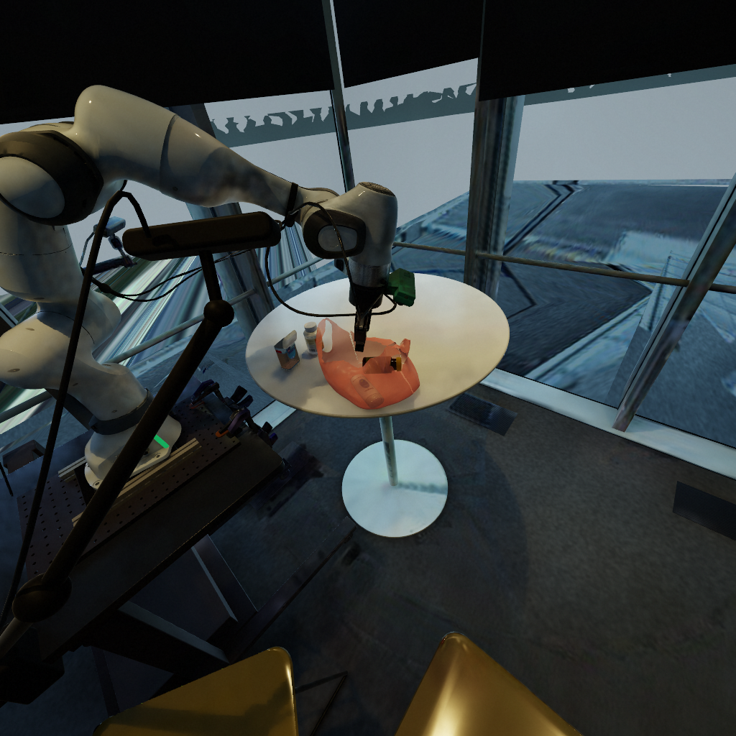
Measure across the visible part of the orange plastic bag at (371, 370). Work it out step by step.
True size ≈ 27.1 cm
Opposite edges: (318, 356), (419, 383)
Apparent size = √((419 - 318)² + (383 - 356)²) = 105 px
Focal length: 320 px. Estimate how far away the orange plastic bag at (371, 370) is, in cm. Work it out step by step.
Depth = focal length · true size / apparent size = 320 · 27.1 / 105 = 82.6 cm
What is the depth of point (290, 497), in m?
1.82
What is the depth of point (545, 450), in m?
1.84
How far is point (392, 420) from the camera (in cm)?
216.7
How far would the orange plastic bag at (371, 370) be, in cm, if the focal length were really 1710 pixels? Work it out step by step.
Depth = focal length · true size / apparent size = 1710 · 27.1 / 105 = 441.3 cm
